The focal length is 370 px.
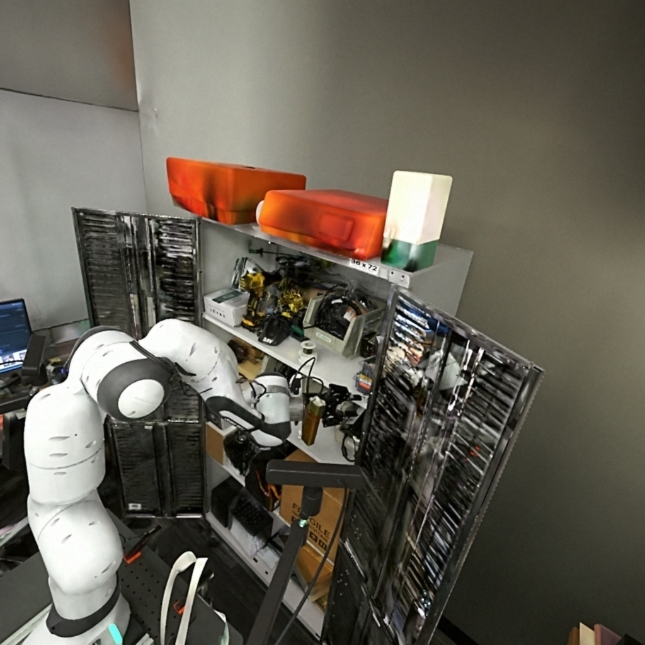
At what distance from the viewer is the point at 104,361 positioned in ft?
1.93

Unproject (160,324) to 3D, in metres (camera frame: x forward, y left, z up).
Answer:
(0.682, 0.298, -0.003)

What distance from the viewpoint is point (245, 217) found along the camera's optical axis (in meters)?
1.16

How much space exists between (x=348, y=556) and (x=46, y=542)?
0.91m

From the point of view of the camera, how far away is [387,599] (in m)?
1.05

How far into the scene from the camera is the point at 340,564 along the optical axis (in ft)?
4.37

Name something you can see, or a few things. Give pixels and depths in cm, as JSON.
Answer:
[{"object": "cabinet door", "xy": [406, 560], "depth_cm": 95.0}, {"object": "orange case", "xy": [336, 218], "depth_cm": 91.5}, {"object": "white box", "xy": [227, 305], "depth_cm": 144.4}]

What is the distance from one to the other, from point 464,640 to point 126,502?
5.807ft

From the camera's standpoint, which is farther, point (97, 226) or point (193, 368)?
point (97, 226)

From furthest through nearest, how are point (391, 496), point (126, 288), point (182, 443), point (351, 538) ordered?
point (182, 443), point (126, 288), point (351, 538), point (391, 496)

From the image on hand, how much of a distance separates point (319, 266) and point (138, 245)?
26.87 inches

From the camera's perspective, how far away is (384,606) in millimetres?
1067

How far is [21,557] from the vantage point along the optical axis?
1769 millimetres

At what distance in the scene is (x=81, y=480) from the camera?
61.4cm

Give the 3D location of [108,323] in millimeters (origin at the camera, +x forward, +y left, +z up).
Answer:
(1501, 869, -4)

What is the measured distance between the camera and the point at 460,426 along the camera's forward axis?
74.7 centimetres

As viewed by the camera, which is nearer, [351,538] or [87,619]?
[87,619]

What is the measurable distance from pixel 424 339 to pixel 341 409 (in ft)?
1.94
